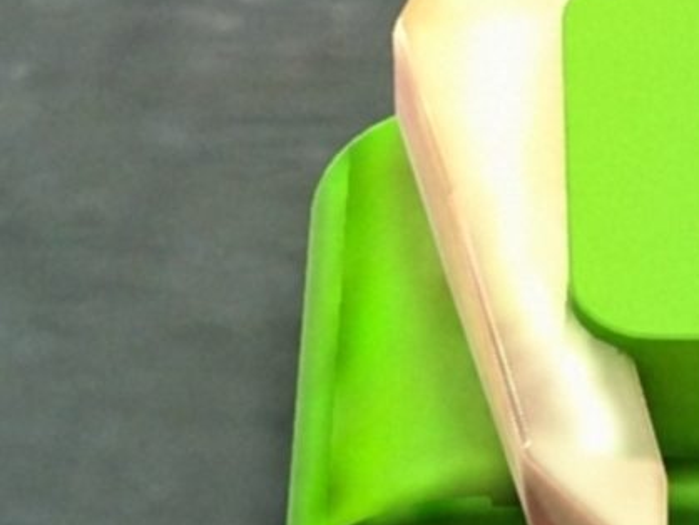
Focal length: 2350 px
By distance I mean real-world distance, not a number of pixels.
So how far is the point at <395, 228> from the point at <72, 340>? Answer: 6.0 cm
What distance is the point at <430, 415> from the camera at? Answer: 26.0 cm
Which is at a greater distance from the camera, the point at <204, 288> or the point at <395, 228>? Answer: The point at <204, 288>
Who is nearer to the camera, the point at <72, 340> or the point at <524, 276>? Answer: The point at <524, 276>
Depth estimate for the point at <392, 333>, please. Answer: 27.2 cm
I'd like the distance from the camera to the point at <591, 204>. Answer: 25.4 cm
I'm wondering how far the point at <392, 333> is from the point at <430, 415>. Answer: 1.5 cm
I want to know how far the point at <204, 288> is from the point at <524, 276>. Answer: 8.7 cm
